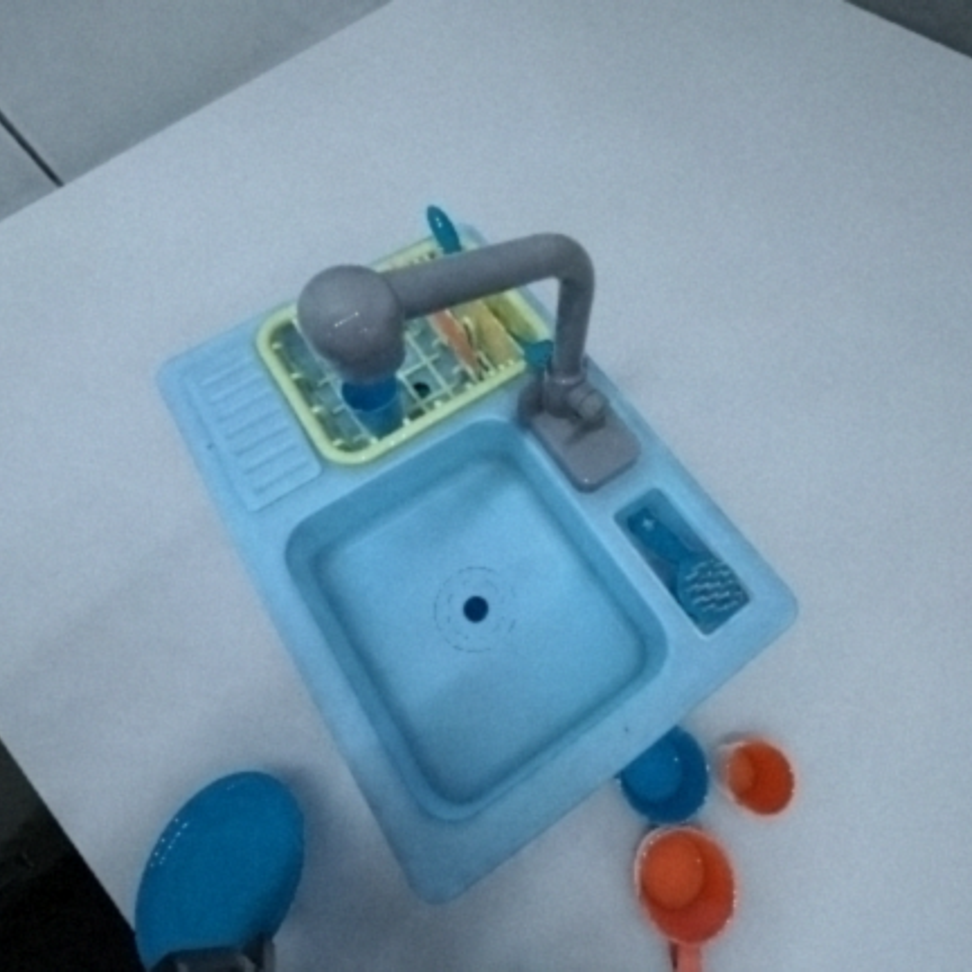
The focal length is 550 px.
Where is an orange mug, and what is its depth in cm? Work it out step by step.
Pixel: (673, 856)
Edges: (645, 915), (734, 873)
Apparent size = sqrt((734 - 645)**2 + (915 - 873)**2) = 98 px
Actual size ~ 5.8 cm
Distance from the camera = focal length * actual size / apparent size = 550 * 5.8 / 98 = 32.6 cm
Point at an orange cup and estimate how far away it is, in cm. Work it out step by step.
Pixel: (732, 770)
Edges: (734, 800), (774, 747)
Apparent size = sqrt((774 - 734)**2 + (800 - 747)**2) = 66 px
Actual size ~ 4.2 cm
Distance from the camera = focal length * actual size / apparent size = 550 * 4.2 / 66 = 35.0 cm
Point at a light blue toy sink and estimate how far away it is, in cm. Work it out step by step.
Pixel: (554, 635)
Edges: (283, 645), (654, 431)
Apparent size = sqrt((654 - 283)**2 + (645 - 431)**2) = 428 px
Actual size ~ 26.5 cm
Distance from the camera = focal length * actual size / apparent size = 550 * 26.5 / 428 = 34.1 cm
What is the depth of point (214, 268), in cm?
54.8
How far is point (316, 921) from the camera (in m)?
0.342
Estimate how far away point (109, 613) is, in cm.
41.4
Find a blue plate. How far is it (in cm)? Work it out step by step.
Pixel: (248, 860)
Edges: (139, 882), (305, 845)
Apparent size = sqrt((305 - 139)**2 + (882 - 845)**2) = 170 px
Actual size ~ 10.0 cm
Distance from the camera = focal length * actual size / apparent size = 550 * 10.0 / 170 = 32.4 cm
